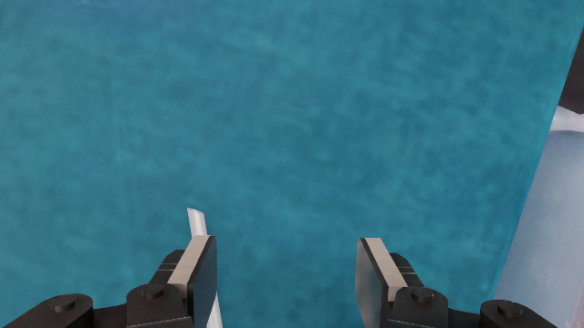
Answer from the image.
For this image, determine the depth of the spot at pixel (231, 290). Measure in centimetres. 33.2 cm
Along the viewing direction, how far away is the spot at pixel (5, 266) in centimetres? 33.3 cm
From this vantage point, how far off is the spot at pixel (512, 143) in centimetres? 33.0 cm
The spot at pixel (231, 290) is how far from the spot at pixel (464, 125) in centimetres? 20.1 cm
Estimate how far from the lens the straw located at (197, 220) is. Measure in centimetres. 32.1 cm
